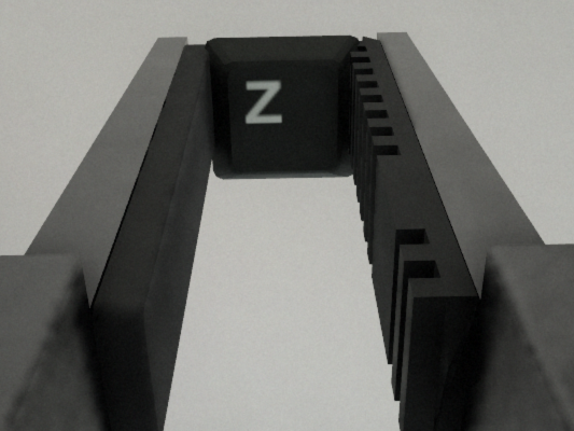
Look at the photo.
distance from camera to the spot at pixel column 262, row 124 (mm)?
Roughly 88 millimetres
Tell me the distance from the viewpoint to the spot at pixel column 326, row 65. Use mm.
Roughly 85 millimetres
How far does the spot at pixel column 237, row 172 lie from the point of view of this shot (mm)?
Roughly 91 millimetres
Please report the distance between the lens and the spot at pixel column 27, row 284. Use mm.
Roughly 41 millimetres
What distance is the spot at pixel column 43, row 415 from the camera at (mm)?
Roughly 37 millimetres
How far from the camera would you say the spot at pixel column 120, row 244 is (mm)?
Roughly 52 millimetres
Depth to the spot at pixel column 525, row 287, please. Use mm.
Roughly 40 millimetres
